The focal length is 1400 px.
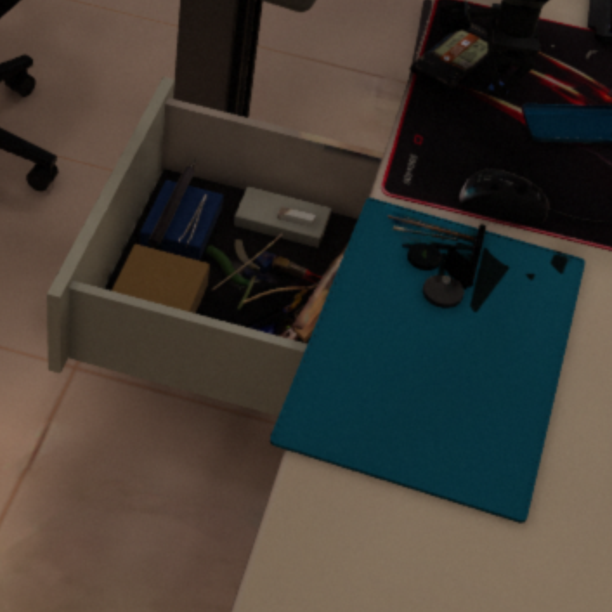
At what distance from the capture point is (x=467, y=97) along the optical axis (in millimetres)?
2074

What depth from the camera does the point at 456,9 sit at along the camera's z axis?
2.009 meters

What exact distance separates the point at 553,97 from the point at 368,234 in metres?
0.440

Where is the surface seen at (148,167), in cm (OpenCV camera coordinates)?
(-23.0, -20.2, 204.7)

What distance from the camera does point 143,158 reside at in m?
1.999

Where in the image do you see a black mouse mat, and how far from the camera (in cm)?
(441,167), 195.7 cm

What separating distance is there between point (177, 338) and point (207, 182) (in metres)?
0.401

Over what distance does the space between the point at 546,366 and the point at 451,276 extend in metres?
0.178

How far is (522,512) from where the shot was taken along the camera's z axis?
5.116 ft

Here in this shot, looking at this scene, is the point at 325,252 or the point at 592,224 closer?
the point at 592,224

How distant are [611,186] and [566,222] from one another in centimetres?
11.2

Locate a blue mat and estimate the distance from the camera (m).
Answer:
(444,422), 1.636 m

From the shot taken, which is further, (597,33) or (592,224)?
(597,33)

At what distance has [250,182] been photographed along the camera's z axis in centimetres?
211.4

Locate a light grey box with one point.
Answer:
(250, 217)

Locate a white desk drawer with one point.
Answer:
(221, 146)

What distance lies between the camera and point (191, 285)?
1.901 meters

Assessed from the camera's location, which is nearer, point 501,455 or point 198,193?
point 501,455

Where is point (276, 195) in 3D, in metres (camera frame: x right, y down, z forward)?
(-0.044, -0.164, 2.084)

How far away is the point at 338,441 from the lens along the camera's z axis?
62.83 inches

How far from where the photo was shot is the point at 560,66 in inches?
84.92
